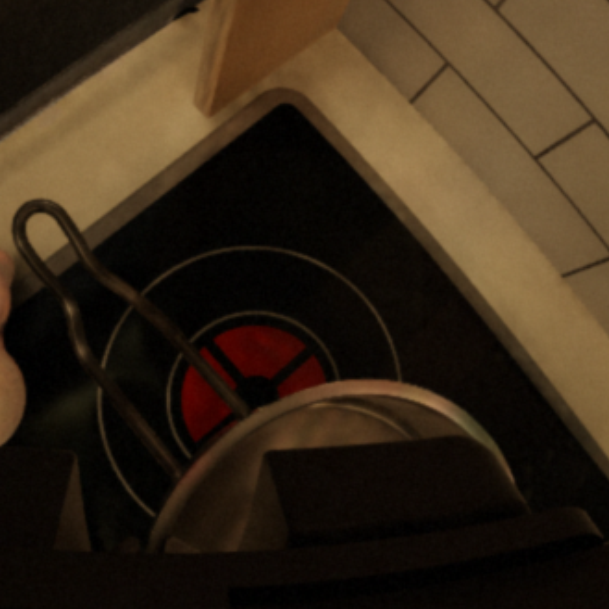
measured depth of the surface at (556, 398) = 26.0 cm.
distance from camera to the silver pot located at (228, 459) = 17.0 cm.
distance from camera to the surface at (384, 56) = 25.8 cm.
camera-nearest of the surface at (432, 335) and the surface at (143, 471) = The surface at (143, 471).
